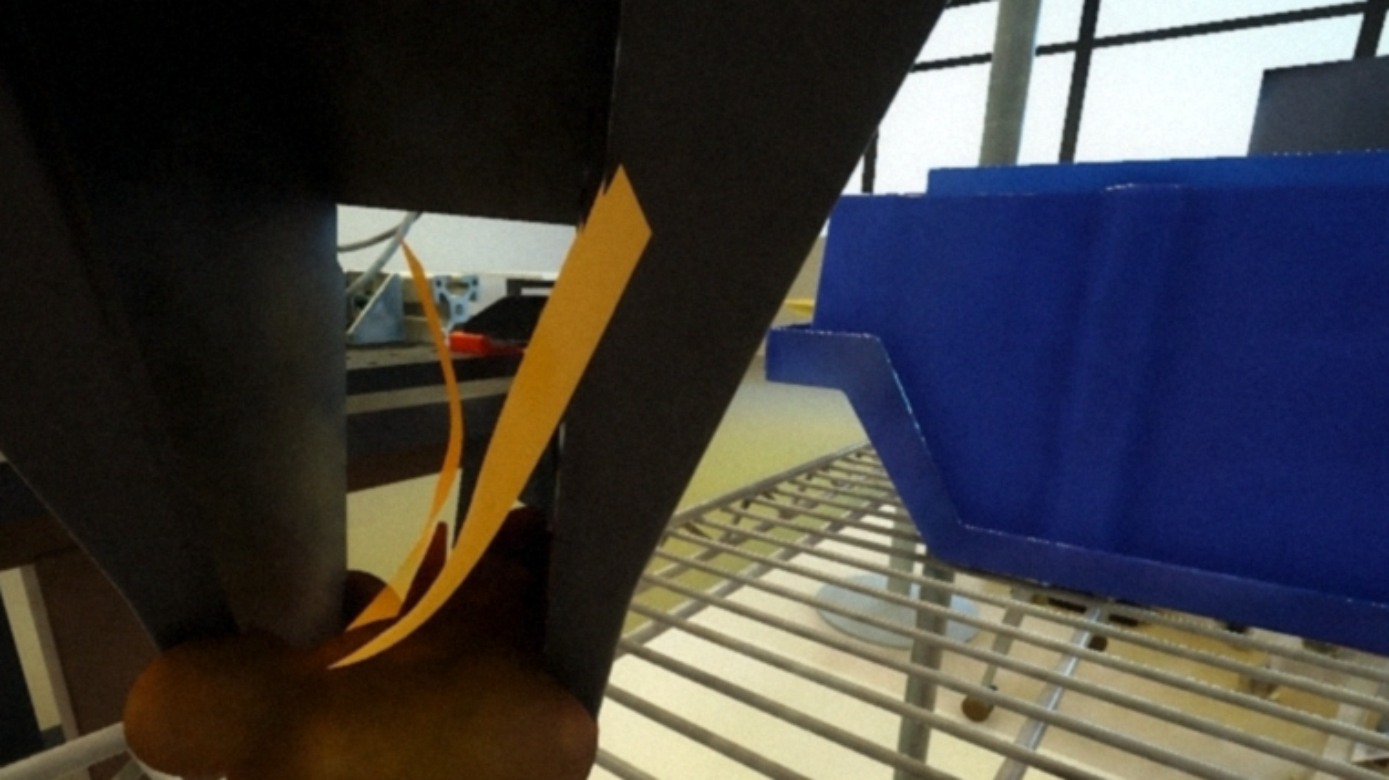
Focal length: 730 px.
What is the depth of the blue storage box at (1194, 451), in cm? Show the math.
True span: about 13.7 cm
Endpoints: (1194, 158), (1194, 615)
Span in the image = 615 - 158 = 457 px
Distance = focal length * true span / span in the image = 730 * 13.7 / 457 = 21.9 cm
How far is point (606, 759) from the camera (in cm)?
15.5
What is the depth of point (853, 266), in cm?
27.1
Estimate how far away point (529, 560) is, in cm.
9.0
